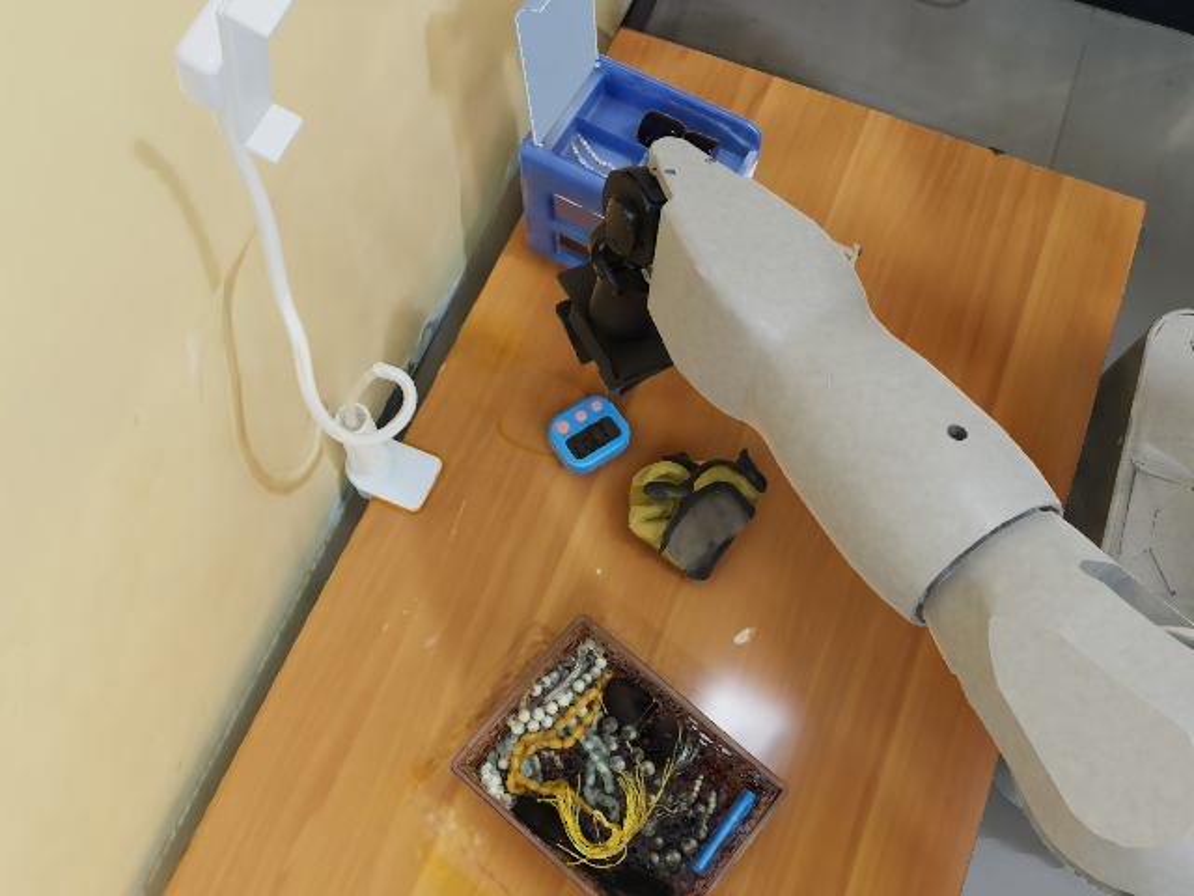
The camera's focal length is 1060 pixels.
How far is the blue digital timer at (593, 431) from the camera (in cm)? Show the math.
True size ≈ 7.0 cm
Edge pixels: (557, 453), (620, 415)
Apparent size = √((620 - 557)² + (453 - 415)²) = 74 px
Distance = focal length · true size / apparent size = 1060 · 7.0 / 74 = 100.3 cm
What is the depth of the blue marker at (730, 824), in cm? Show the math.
True size ≈ 7.6 cm
Edge pixels: (697, 873), (752, 793)
Apparent size = √((752 - 697)² + (873 - 793)²) = 97 px
Distance = focal length · true size / apparent size = 1060 · 7.6 / 97 = 83.1 cm
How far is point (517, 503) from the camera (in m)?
0.972
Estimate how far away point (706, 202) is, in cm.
63.8
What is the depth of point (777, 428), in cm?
58.1
